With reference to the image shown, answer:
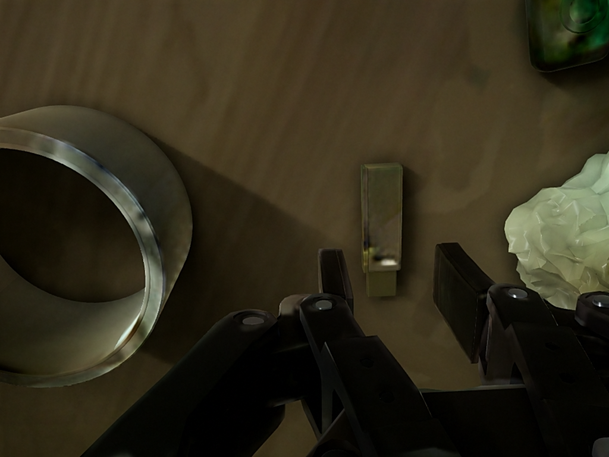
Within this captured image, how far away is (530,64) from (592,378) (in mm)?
134

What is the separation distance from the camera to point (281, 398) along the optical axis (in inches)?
4.67

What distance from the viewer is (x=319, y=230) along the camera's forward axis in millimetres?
211

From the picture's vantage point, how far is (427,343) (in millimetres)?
231

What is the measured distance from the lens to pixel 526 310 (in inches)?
4.57

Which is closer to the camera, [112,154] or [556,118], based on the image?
[112,154]

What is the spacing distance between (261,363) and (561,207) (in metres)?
0.140

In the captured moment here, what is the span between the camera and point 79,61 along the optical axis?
0.186 meters

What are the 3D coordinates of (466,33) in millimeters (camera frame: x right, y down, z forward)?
(59, -71, 186)

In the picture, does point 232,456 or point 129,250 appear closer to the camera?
point 232,456

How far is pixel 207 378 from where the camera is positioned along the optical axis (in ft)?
0.324

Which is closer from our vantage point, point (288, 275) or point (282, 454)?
point (288, 275)

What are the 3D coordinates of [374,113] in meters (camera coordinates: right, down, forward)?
(0.026, -0.043, 0.195)

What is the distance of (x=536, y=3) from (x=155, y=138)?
14.3 cm

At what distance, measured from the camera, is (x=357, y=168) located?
0.664 ft

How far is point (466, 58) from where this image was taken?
0.619ft

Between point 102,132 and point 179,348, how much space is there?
0.104m

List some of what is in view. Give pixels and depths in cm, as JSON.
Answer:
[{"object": "memory stick", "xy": [382, 231], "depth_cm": 20.4}, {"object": "whitish tape roll", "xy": [56, 346], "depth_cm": 18.9}]
